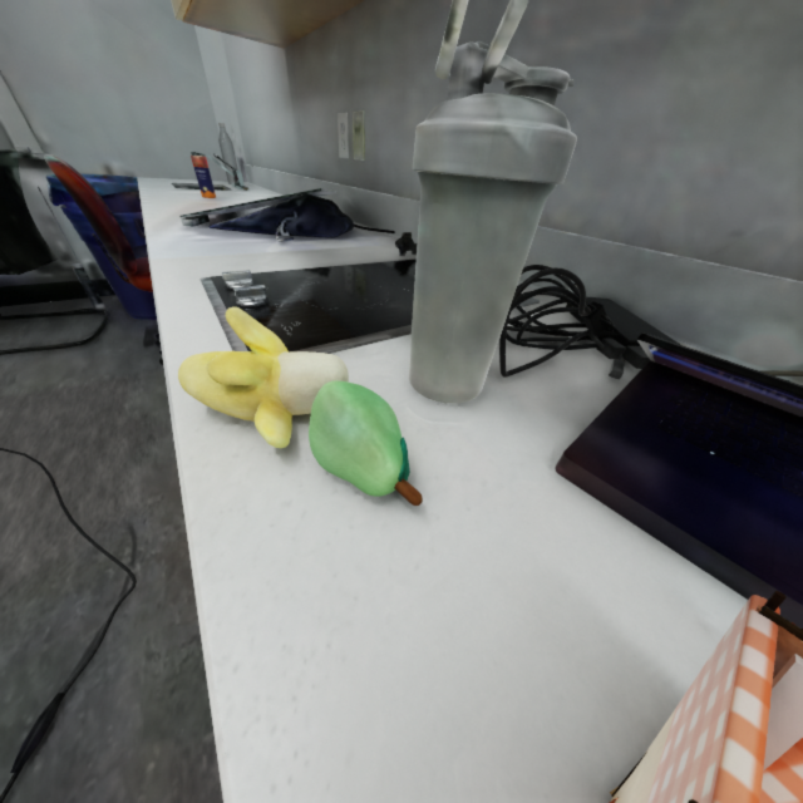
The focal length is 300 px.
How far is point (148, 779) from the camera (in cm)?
63.0
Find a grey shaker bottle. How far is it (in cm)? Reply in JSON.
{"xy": [449, 343], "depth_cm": 23.7}
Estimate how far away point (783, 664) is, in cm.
6.7
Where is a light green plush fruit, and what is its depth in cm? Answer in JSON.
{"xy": [364, 419], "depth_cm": 18.2}
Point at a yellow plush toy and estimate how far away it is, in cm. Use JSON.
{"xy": [237, 379], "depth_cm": 19.8}
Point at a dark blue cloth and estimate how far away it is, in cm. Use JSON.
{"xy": [306, 217], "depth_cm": 75.7}
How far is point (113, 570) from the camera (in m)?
0.932
